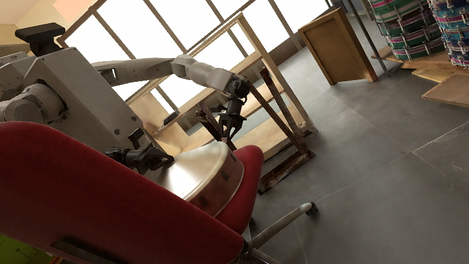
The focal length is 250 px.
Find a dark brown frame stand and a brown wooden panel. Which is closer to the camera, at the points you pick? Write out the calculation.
Dark brown frame stand: pixel (278, 176), depth ≈ 142.4 cm
Brown wooden panel: pixel (333, 27), depth ≈ 164.7 cm
Compare the depths: 142.4 < 164.7
Closer: dark brown frame stand
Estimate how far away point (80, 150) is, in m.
0.42
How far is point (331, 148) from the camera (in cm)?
137.6
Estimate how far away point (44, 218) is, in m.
0.47
